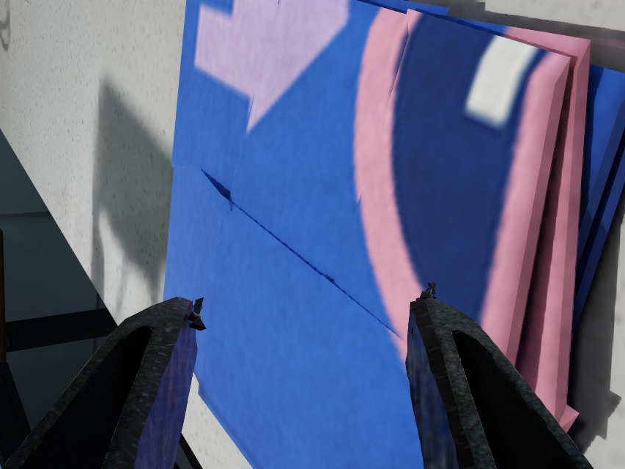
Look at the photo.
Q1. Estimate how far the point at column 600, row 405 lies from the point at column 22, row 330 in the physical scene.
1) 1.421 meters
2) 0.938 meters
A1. 1)

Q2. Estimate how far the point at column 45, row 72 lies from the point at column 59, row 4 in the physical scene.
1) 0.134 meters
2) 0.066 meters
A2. 2)

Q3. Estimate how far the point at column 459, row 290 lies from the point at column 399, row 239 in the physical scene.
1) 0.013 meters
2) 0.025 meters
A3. 2)

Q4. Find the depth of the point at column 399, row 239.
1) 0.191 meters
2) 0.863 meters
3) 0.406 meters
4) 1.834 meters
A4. 1)

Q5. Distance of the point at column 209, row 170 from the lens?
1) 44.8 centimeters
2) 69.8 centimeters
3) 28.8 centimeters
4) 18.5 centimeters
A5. 3)

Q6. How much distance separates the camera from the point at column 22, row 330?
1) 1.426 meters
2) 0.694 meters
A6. 1)

